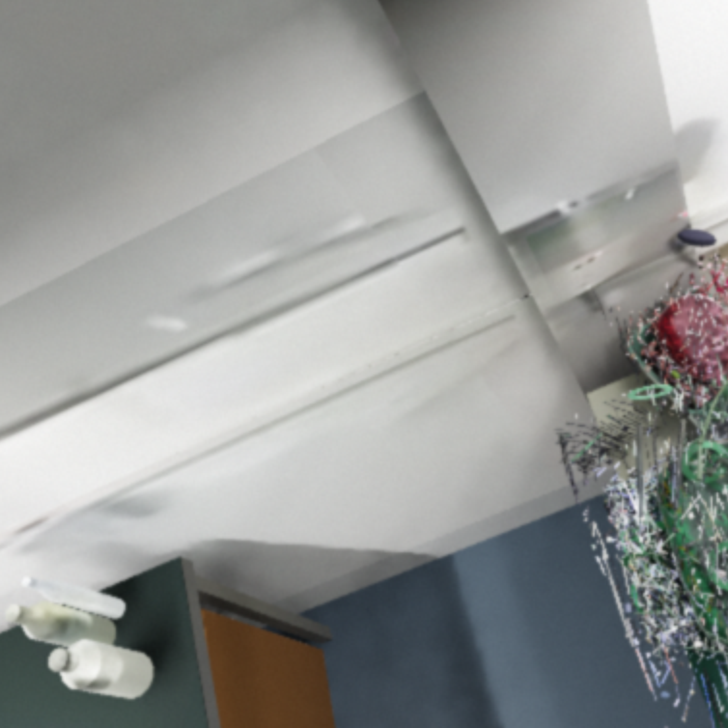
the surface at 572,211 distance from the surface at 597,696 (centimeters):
129
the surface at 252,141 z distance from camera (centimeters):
113
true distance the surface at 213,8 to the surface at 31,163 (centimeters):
27
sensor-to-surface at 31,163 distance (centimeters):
109
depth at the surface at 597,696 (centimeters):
209
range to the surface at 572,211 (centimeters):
129
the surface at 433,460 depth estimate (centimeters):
192
